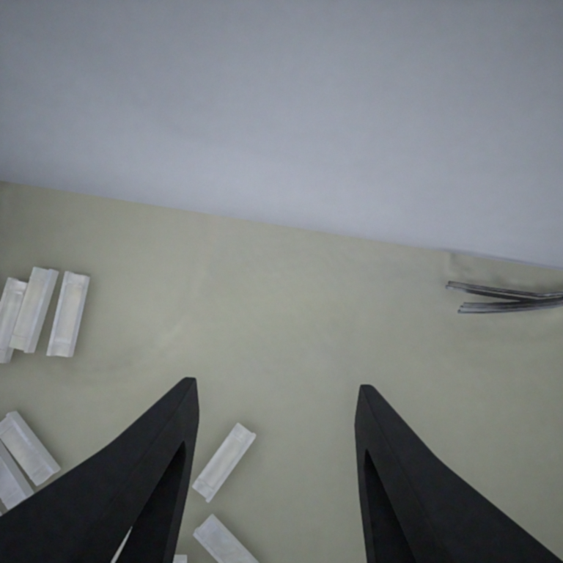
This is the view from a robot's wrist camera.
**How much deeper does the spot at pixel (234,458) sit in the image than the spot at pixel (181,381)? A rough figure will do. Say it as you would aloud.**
Five centimetres

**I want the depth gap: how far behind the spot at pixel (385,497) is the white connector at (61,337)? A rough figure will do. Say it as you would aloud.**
Seven centimetres

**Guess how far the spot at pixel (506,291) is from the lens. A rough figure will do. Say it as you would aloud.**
Sixteen centimetres

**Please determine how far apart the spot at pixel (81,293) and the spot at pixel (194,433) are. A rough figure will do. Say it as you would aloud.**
Eight centimetres

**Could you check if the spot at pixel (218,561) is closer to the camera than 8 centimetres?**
No

